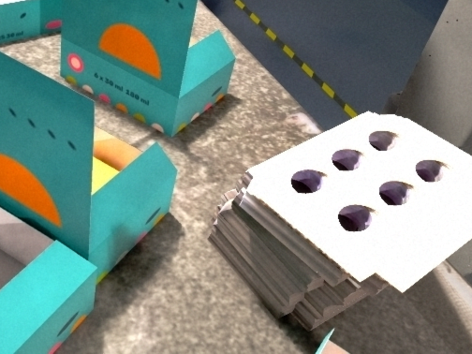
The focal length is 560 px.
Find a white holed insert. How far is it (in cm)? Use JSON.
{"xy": [425, 247], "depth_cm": 46.7}
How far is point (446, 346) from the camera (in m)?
0.551
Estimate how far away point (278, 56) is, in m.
2.282
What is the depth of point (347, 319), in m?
0.556
